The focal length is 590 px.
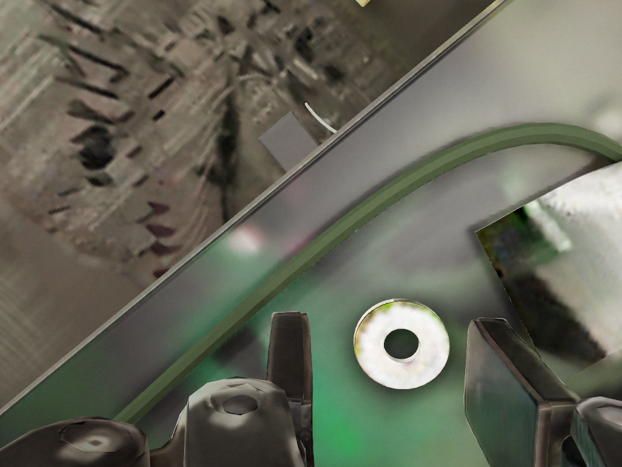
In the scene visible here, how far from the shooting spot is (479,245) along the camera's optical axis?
13.2 cm

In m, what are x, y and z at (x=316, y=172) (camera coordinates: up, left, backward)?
(0.013, -0.001, -0.129)

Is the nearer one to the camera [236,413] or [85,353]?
[236,413]

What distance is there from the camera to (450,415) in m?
0.14

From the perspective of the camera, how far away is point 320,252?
126 mm

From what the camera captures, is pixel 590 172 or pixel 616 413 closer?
pixel 616 413

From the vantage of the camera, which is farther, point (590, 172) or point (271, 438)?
point (590, 172)

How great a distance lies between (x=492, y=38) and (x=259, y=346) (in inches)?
3.35

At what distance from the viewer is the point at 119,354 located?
13.8cm

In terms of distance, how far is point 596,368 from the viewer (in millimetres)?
139

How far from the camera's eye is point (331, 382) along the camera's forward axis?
0.14 m

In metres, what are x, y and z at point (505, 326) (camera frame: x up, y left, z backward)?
(-0.018, -0.037, -0.111)

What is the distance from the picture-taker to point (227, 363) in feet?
0.46

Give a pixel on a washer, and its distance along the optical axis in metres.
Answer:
(437, 352), 0.135 metres

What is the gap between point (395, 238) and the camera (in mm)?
132

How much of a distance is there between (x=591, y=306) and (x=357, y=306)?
5.2 cm

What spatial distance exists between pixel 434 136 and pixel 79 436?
91mm
